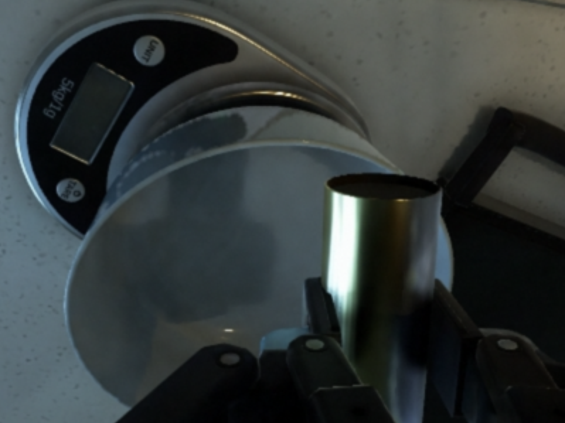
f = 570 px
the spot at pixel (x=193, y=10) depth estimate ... 26.6 centimeters
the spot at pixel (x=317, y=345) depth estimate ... 12.2 centimeters
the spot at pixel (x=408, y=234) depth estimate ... 14.1 centimeters
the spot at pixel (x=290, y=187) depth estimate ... 30.3 centimeters
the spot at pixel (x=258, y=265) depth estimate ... 32.9 centimeters
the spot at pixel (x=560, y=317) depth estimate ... 44.0 centimeters
